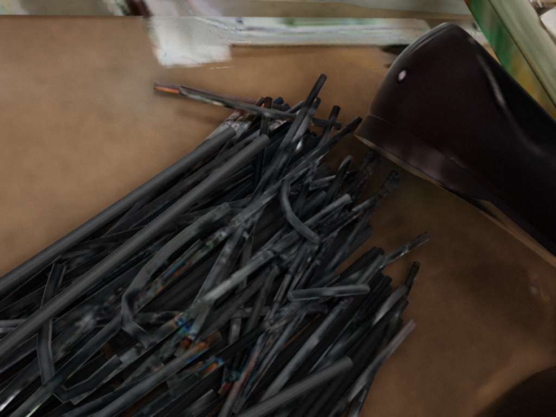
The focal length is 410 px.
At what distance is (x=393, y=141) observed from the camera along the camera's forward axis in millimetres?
197

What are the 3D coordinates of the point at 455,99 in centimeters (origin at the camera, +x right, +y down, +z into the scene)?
(8.0, -4.9, 18.5)

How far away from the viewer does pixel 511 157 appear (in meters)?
0.190

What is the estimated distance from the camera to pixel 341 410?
8.21 inches

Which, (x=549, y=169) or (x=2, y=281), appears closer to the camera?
(x=2, y=281)

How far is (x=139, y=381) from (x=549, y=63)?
0.929ft

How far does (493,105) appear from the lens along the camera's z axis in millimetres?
184

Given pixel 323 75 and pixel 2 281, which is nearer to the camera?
pixel 2 281

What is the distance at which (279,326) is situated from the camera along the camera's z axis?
20.3cm

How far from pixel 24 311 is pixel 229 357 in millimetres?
90

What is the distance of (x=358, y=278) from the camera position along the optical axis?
22.5 centimetres

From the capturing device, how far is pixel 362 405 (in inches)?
8.47

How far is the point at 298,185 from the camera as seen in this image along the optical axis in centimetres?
22.8

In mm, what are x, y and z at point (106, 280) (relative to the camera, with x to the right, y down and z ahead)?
(-80, 34, 191)

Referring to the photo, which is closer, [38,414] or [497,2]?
[38,414]

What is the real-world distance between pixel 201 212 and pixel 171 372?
75 millimetres

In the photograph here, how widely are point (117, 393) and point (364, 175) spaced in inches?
6.59
